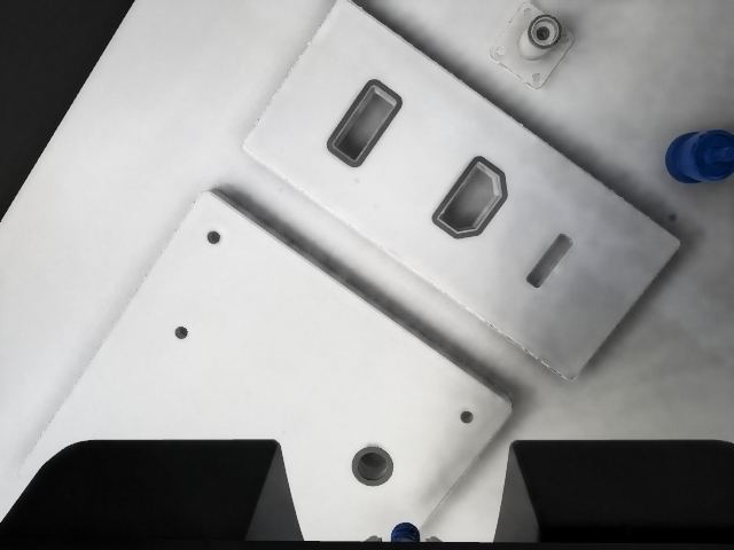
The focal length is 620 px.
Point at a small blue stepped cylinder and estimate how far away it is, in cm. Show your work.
Location: (705, 156)
Edges: (699, 132), (699, 182)
Size in the image = 182 - 132 = 50 px
Actual size ≈ 1.3 cm
Distance from the camera = focal length * actual size / size in the image = 620 * 1.3 / 50 = 16.1 cm
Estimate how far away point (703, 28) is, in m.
0.172
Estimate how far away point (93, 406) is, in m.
0.188
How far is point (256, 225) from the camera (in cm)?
17.8
